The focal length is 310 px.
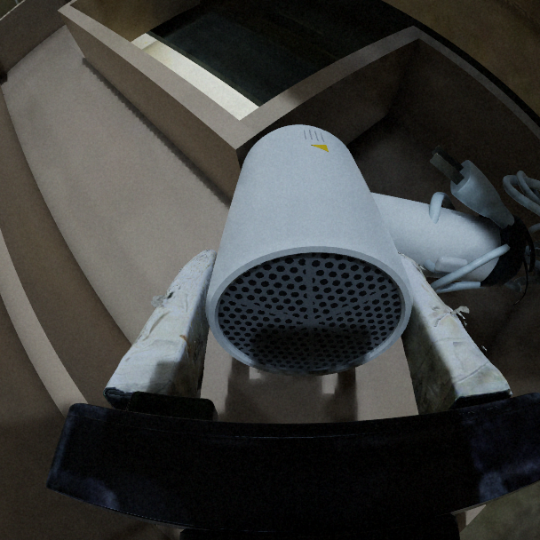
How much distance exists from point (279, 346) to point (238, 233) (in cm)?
4.5

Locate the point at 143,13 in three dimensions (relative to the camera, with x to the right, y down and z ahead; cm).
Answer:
(-21.9, -42.9, 36.6)

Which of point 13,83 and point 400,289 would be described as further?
point 13,83

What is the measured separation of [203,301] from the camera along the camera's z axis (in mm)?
104

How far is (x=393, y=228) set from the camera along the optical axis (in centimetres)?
13.1

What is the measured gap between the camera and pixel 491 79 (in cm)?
38.2

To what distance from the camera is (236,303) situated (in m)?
0.097

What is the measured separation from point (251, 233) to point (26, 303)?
178mm

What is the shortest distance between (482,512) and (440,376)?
0.953ft

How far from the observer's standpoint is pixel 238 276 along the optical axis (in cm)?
8.7

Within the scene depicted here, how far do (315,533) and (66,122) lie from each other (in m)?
0.502

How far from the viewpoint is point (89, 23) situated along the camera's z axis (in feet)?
0.781

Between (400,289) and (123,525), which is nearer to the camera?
(400,289)

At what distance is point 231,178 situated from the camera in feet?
0.776

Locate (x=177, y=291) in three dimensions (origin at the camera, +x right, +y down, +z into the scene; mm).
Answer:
(-31, 7, 100)

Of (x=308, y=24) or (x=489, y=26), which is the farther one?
(x=308, y=24)

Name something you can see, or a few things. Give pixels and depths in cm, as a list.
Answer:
- white hair dryer [311, 207]: 9.0 cm

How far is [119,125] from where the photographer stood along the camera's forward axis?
13.15 inches
